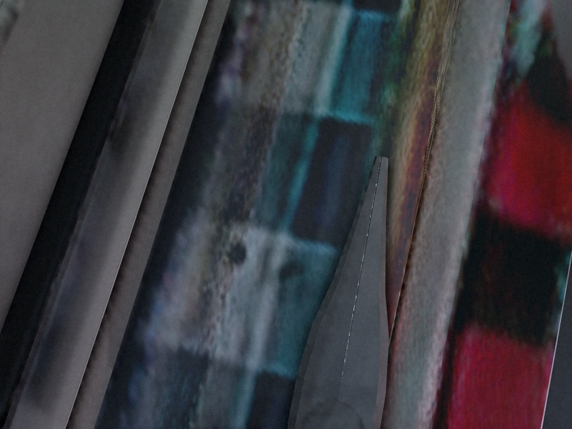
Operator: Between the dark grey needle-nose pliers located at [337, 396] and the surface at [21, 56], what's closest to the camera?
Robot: surface at [21, 56]
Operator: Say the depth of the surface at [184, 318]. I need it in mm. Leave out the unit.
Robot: 122
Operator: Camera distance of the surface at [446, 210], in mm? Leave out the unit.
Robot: 120
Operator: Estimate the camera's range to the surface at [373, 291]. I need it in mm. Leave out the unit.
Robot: 114
